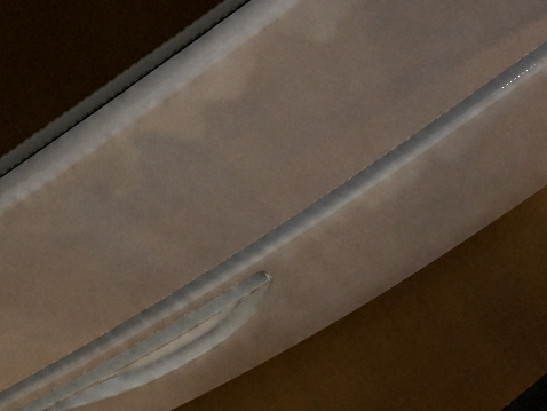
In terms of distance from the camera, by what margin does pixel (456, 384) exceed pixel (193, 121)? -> 34.9 centimetres
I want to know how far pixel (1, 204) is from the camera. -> 21.6 centimetres
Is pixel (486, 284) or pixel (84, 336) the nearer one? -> pixel (84, 336)
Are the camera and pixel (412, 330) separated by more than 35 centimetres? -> yes
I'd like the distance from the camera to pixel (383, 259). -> 46.1 centimetres
